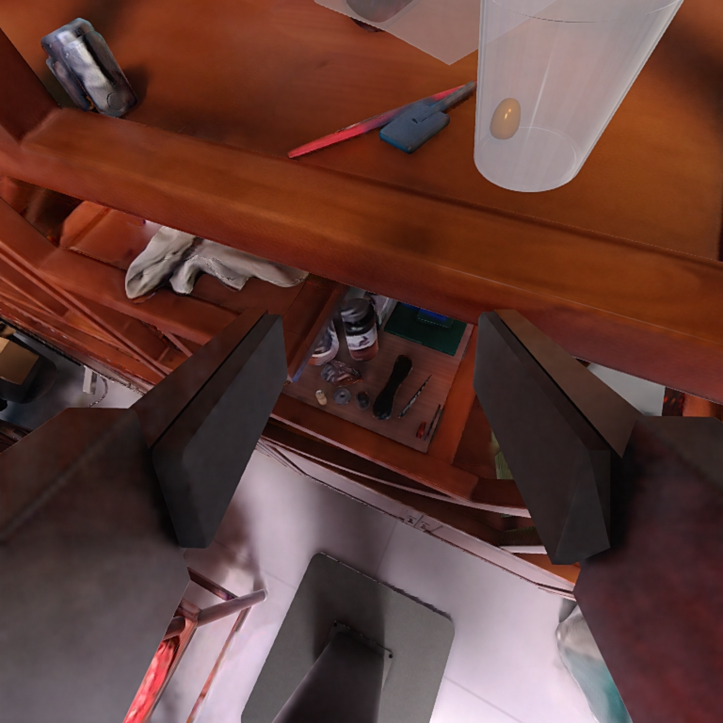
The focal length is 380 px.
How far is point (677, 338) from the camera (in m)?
0.105
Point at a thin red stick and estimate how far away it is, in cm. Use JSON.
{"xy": [324, 140], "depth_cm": 15.7}
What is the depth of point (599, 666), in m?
0.928
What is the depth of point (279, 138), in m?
0.166
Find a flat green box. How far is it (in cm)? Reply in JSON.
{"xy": [396, 324], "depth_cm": 54.2}
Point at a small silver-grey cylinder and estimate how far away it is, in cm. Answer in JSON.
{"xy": [91, 81], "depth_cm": 16.6}
